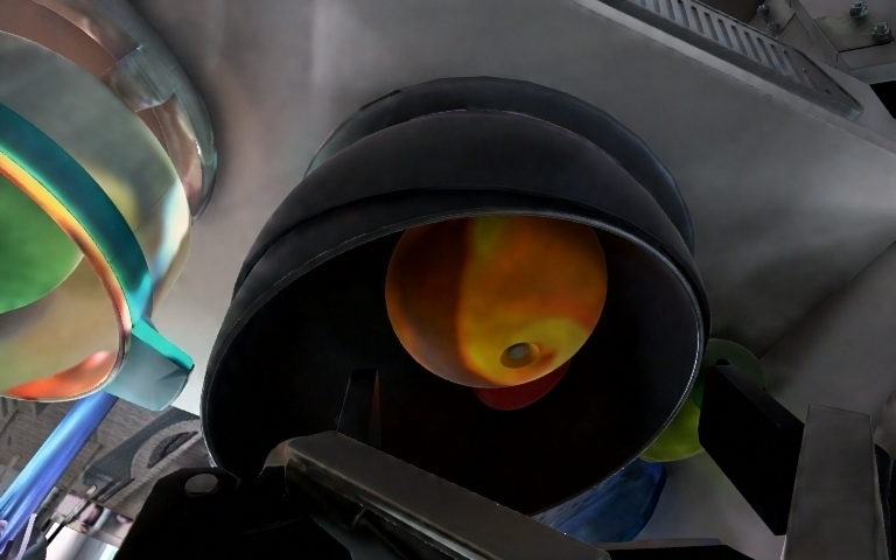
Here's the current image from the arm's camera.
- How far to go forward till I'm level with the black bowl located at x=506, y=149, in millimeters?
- 31 mm
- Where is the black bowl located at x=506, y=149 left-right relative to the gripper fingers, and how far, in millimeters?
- left 5 mm
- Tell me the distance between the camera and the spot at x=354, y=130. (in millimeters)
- 242 mm
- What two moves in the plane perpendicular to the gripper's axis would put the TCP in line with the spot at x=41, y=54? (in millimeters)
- left 147 mm; up 83 mm
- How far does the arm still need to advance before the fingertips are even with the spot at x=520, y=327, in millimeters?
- 33 mm
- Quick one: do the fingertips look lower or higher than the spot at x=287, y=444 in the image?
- higher
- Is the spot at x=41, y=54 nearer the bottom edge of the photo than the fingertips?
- no
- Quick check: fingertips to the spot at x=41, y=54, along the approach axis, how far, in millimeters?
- 68 mm
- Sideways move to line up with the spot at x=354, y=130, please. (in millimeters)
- left 53 mm
